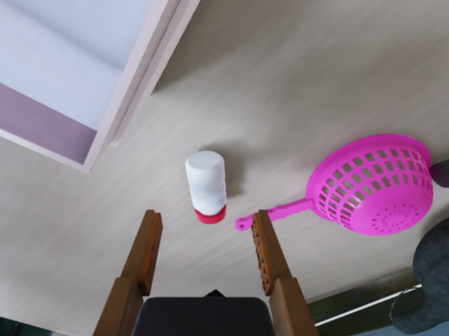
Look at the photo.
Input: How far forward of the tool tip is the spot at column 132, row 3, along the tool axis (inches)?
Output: 1.3 in ahead.
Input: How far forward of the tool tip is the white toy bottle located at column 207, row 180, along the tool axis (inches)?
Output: 0.5 in ahead.
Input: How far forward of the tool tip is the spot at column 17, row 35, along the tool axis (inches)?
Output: 0.5 in ahead.
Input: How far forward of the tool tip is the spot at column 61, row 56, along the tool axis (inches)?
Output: 0.6 in ahead.
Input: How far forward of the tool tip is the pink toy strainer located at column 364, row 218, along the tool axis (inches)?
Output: 0.2 in ahead.
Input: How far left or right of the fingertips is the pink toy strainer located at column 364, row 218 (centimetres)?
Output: Close to 8.9 cm right.
